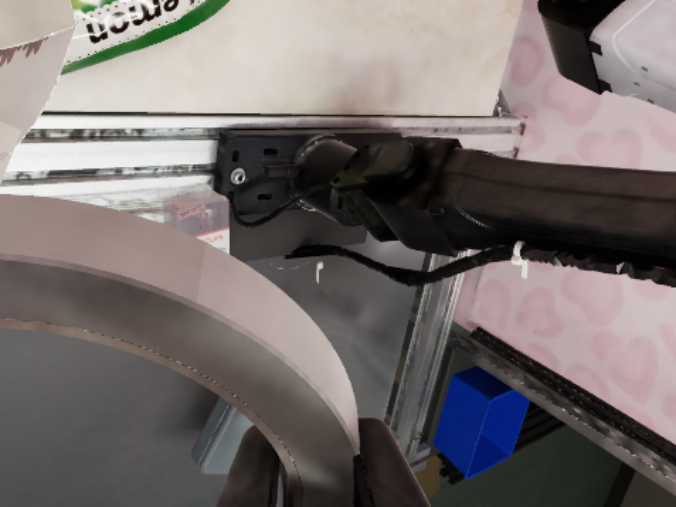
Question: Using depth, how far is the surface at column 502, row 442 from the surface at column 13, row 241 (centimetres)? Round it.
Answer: 104 cm

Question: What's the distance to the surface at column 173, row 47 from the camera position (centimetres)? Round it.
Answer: 45 cm

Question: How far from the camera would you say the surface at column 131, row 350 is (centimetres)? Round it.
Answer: 8 cm

